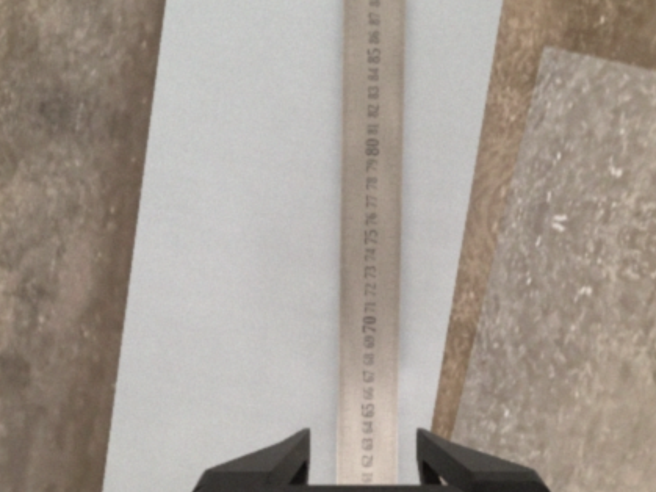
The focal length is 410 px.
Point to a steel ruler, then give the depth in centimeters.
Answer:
(364, 452), 23.6 centimeters

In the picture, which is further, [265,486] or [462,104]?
[462,104]

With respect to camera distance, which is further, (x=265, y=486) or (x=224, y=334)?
(x=224, y=334)

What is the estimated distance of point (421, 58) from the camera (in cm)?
22.5

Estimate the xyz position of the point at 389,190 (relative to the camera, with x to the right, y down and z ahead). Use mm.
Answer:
(34, -31, 228)

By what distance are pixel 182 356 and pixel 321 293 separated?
0.292 feet

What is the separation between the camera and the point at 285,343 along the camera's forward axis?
0.24 meters

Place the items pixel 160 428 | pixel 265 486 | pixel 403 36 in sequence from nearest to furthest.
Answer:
pixel 265 486
pixel 403 36
pixel 160 428

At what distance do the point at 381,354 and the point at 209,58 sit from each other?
0.19m

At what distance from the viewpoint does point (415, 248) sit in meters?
0.23

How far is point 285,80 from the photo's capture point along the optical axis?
9.08 inches

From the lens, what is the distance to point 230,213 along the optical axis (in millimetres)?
236

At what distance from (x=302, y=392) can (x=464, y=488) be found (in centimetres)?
13.8

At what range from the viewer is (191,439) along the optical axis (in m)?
0.24

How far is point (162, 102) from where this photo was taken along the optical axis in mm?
236

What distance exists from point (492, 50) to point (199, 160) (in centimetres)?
17.6

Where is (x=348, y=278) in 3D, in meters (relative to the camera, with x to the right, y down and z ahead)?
(0.012, 0.018, 0.232)

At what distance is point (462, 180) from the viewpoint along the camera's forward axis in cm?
22.7
